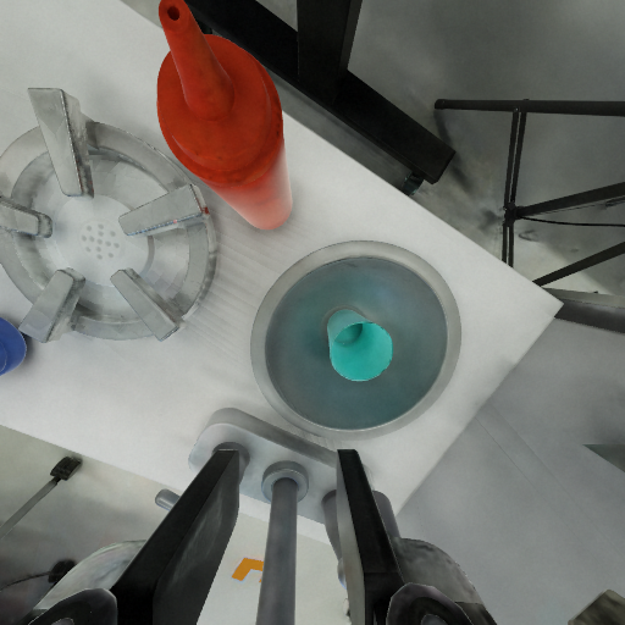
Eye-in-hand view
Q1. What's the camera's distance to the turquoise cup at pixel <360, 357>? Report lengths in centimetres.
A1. approximately 20.3cm

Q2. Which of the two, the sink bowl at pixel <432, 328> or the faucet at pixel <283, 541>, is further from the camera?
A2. the sink bowl

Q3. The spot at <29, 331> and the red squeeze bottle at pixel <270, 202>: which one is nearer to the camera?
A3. the red squeeze bottle at pixel <270, 202>

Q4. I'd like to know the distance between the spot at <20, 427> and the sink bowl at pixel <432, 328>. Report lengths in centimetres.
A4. approximately 34.4cm

